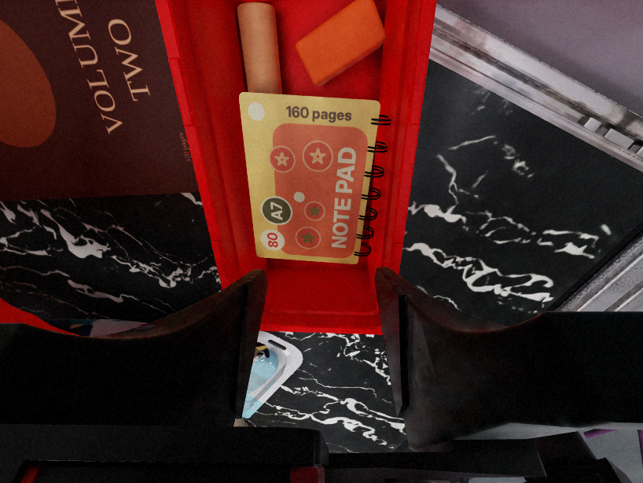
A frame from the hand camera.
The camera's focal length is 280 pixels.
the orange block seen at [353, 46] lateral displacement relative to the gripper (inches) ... 0.7 to the right
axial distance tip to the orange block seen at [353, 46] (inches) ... 3.6
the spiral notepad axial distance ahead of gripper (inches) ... 2.3
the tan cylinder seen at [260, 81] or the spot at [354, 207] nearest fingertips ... spot at [354, 207]
